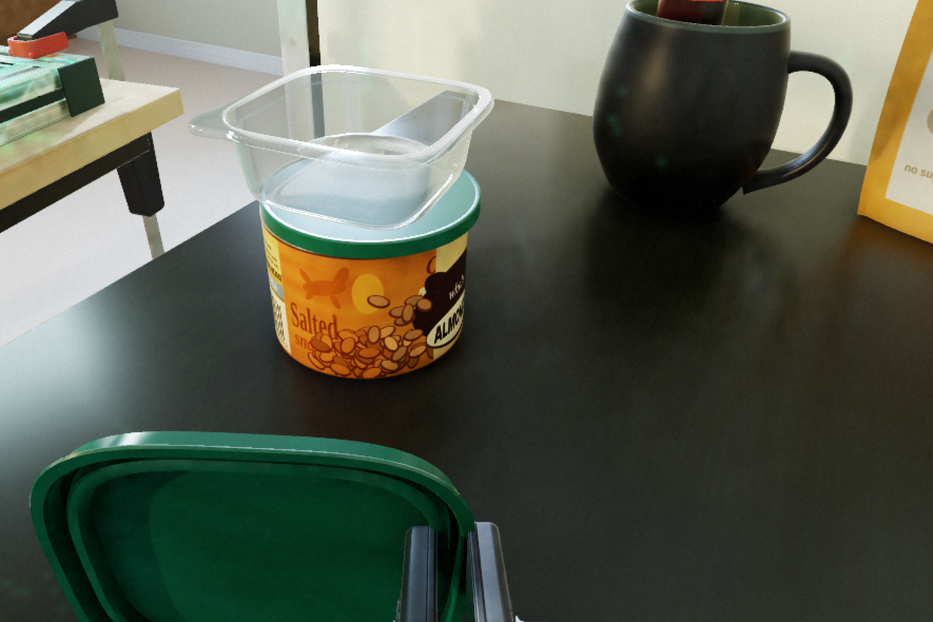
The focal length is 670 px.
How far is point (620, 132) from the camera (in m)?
0.381
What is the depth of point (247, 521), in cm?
14.0
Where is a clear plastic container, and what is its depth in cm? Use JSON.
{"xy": [300, 105], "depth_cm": 28.3}
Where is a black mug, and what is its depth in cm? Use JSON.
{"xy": [711, 131], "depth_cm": 35.6}
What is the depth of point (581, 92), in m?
0.667
